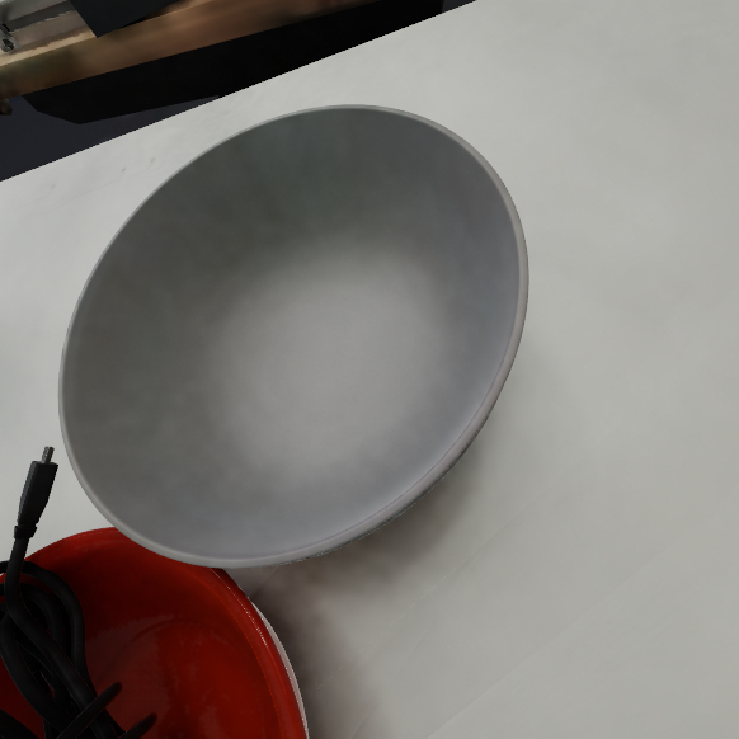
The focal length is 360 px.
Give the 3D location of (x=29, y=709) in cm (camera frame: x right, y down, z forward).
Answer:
(-13.8, 13.8, 13.7)

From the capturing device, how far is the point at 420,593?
5.51 inches

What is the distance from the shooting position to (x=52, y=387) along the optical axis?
23.6cm

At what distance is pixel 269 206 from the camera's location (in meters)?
0.18

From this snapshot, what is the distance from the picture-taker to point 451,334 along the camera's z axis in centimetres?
15.4

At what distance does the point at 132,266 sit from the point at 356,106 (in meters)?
0.12

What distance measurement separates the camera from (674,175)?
190 millimetres

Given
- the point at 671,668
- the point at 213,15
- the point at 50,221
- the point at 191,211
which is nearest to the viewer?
the point at 671,668

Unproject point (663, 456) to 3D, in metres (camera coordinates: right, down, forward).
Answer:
(0.113, 0.034, 0.141)

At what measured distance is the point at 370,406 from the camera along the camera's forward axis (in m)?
0.16

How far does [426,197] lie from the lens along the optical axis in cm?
15.2

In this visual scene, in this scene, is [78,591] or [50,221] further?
[50,221]

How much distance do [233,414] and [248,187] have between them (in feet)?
0.36

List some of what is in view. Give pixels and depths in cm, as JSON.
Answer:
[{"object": "grey bowl", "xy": [246, 357], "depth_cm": 18.7}, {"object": "black cable", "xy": [14, 621], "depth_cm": 11.6}]

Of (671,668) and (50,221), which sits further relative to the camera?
(50,221)

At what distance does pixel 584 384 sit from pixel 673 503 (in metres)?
0.05

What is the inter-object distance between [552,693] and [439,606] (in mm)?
42

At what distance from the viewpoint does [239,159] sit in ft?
0.53
